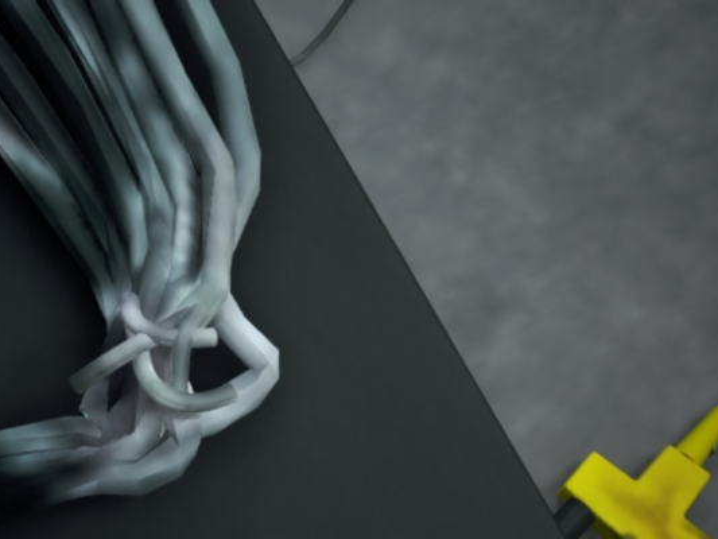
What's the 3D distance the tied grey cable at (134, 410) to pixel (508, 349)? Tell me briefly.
approx 109.8 centimetres
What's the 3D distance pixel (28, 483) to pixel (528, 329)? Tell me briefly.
approx 111.3 centimetres
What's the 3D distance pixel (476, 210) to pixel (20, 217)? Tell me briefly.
approx 109.4 centimetres
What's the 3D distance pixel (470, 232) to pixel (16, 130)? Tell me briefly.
approx 109.5 centimetres
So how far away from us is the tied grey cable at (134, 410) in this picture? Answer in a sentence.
Its depth is about 32.6 centimetres.
